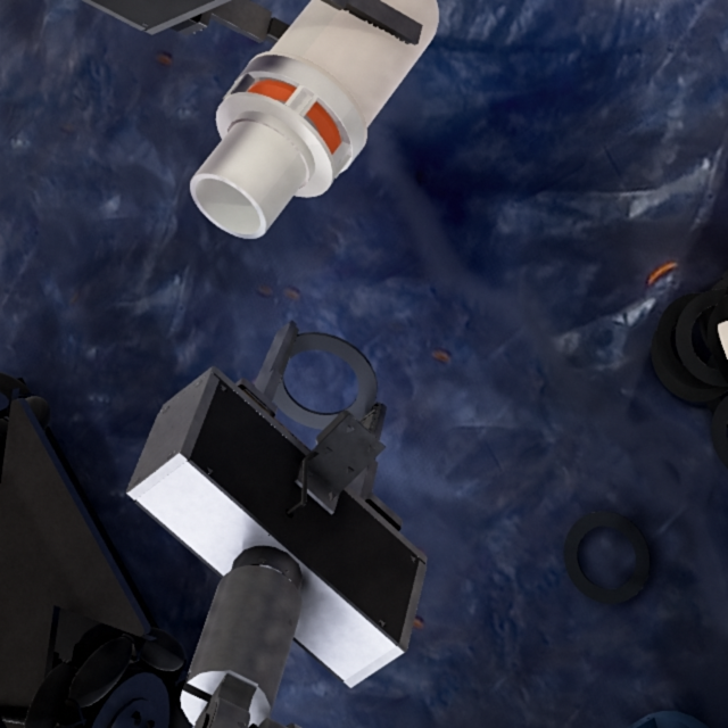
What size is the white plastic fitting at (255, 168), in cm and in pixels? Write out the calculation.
Physical span: about 10.6 cm
Edges: (212, 222), (328, 78)
Span in pixels = sqrt((328 - 212)^2 + (222 - 78)^2) = 185 px
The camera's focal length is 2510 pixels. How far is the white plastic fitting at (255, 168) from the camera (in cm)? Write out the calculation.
Distance = focal length * physical span / span in pixels = 2510 * 10.6 / 185 = 143.8 cm
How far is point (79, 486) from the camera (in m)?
1.95
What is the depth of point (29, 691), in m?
1.81
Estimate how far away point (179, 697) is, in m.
1.88
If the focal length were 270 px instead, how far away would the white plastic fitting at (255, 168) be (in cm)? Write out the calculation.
Distance = focal length * physical span / span in pixels = 270 * 10.6 / 185 = 15.5 cm
